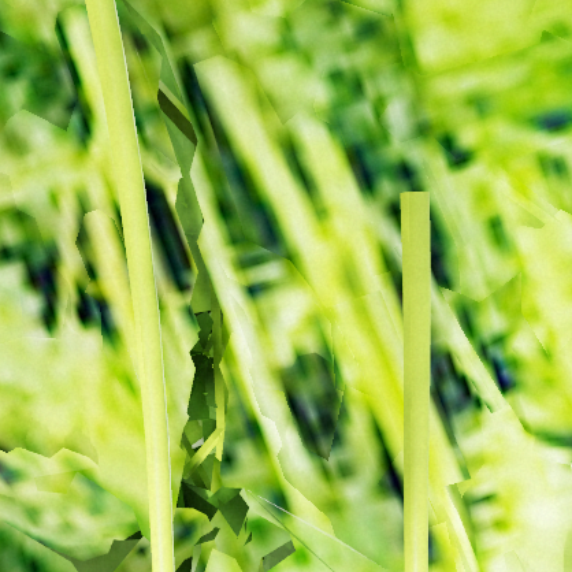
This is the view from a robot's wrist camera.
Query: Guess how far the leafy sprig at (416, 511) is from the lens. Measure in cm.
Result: 12.5 cm
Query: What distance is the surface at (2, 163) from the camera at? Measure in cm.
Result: 14.7 cm
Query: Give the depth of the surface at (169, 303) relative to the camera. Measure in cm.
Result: 13.5 cm
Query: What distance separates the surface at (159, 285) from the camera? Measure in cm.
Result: 13.6 cm
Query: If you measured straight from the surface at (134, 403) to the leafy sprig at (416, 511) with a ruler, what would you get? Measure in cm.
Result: 4.5 cm
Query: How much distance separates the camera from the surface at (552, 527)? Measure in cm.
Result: 13.7 cm
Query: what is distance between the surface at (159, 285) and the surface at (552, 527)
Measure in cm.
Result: 7.1 cm
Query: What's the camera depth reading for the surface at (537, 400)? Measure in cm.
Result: 13.9 cm
